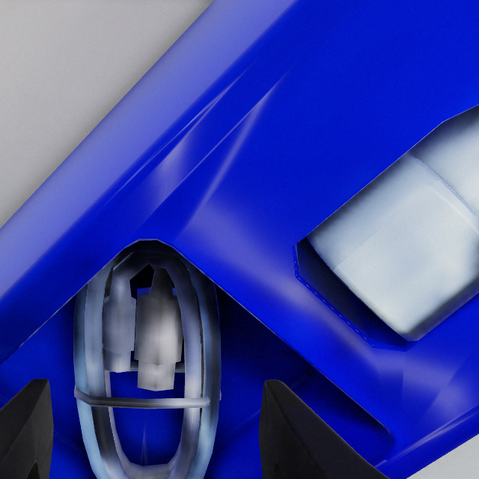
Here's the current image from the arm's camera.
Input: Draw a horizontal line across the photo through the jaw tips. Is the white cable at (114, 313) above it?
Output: Yes.
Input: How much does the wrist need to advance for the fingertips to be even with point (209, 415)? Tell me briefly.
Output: Approx. 6 millimeters.
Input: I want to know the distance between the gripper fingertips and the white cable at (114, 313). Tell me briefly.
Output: Approximately 19 millimeters.
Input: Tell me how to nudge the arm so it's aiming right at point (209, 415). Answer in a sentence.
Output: Slide 11 millimeters right and 9 millimeters down.
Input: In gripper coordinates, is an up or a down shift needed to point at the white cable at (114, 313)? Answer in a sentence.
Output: It's up.
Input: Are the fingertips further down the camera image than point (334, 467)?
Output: No.
